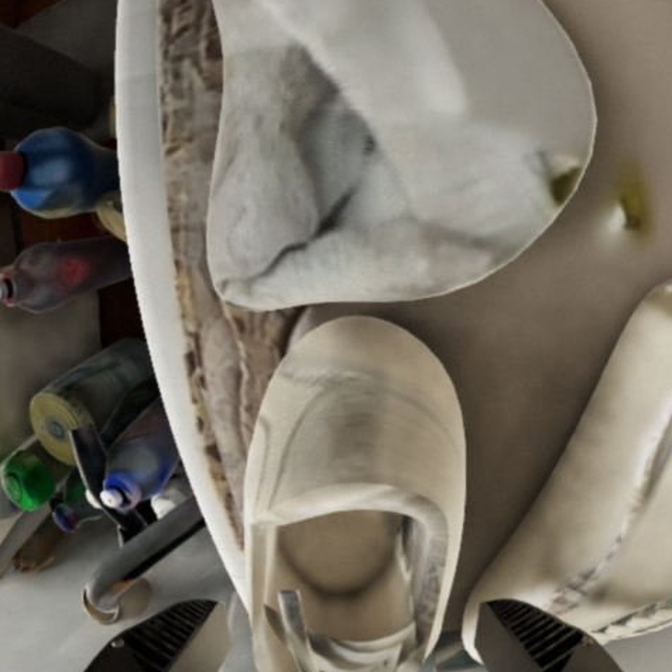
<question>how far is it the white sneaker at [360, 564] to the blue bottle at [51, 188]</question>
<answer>332 millimetres</answer>
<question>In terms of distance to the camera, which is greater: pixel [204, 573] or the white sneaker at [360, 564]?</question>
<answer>Pixel [204, 573]</answer>
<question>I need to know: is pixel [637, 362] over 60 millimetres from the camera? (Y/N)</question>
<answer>Y</answer>
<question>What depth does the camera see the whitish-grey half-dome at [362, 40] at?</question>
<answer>84 millimetres</answer>
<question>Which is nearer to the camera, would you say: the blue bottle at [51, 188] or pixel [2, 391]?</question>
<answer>The blue bottle at [51, 188]</answer>
